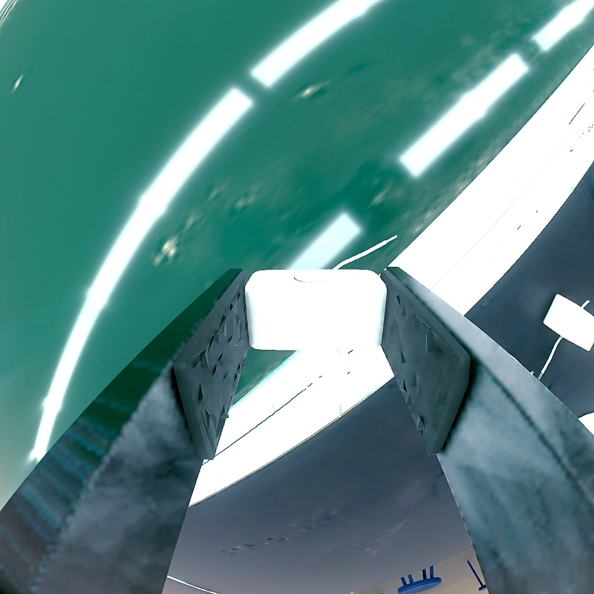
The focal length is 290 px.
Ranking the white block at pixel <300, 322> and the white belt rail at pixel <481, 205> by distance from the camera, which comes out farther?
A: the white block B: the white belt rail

B

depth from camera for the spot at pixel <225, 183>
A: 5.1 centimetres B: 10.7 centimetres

B

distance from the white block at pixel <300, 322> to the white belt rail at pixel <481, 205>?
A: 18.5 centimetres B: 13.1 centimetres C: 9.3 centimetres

C

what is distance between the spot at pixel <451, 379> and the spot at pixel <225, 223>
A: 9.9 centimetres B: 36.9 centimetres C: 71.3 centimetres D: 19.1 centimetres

A

